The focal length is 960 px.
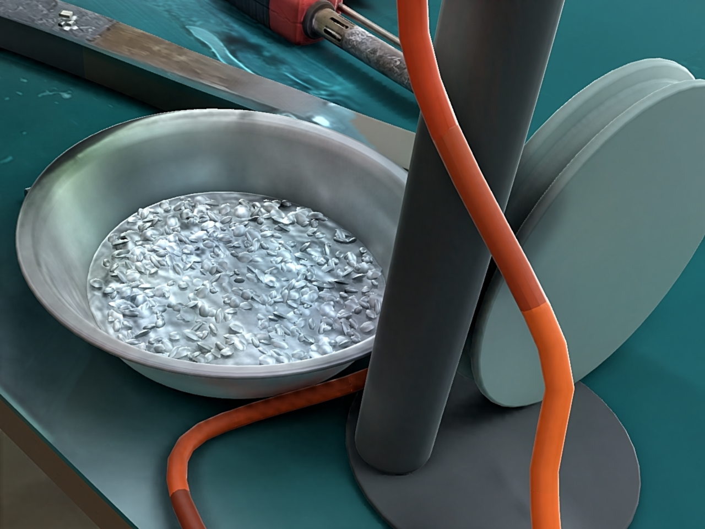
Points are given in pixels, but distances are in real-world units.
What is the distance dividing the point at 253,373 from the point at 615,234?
0.347ft

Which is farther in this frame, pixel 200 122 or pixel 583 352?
pixel 200 122

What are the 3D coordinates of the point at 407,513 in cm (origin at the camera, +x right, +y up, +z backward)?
(1.5, -6.8, -26.1)

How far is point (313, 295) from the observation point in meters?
0.313

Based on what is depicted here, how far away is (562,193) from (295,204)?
143mm

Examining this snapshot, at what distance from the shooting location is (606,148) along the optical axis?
23.2cm

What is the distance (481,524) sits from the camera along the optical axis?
26.0 cm

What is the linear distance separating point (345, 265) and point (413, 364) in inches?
3.71

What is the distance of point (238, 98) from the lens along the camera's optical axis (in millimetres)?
395

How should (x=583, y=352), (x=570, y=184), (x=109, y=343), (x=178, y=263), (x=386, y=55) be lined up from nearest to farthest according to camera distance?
(x=570, y=184) → (x=109, y=343) → (x=583, y=352) → (x=178, y=263) → (x=386, y=55)

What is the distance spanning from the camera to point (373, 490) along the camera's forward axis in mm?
266

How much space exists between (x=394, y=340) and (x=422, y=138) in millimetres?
56

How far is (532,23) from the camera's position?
7.36 inches

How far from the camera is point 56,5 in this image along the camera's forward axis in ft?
1.439

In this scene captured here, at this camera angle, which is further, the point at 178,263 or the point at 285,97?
the point at 285,97

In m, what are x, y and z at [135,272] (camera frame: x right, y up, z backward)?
(-0.070, -0.003, -0.310)

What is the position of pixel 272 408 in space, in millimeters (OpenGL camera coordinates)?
(-24, -42, -282)

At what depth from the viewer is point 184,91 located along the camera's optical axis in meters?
0.402

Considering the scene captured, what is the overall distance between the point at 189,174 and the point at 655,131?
6.77 inches

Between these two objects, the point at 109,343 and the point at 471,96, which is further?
the point at 109,343

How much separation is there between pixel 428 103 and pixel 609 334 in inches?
6.18

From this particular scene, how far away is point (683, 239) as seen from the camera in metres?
0.299

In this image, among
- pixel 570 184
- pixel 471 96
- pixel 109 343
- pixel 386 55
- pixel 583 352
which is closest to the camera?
pixel 471 96
